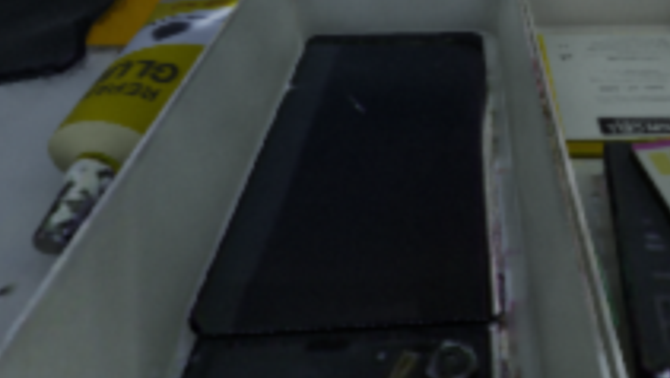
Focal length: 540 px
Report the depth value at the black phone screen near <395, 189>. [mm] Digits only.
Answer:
155
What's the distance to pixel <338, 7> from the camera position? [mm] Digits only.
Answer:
234
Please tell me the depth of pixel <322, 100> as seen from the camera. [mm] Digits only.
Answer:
196
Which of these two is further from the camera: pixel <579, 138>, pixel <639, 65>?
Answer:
pixel <639, 65>
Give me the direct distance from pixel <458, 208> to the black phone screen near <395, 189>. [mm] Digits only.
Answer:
20
